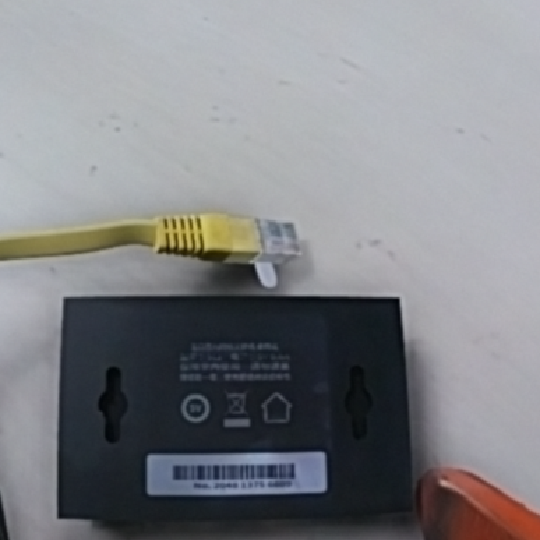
1. I'd like to know the width of the black network box located at (336, 406).
about 5.2 cm
2. The black network box located at (336, 406): how long?
about 8.2 cm
3. For this image, determine the depth of the black network box located at (336, 406).
about 12.9 cm
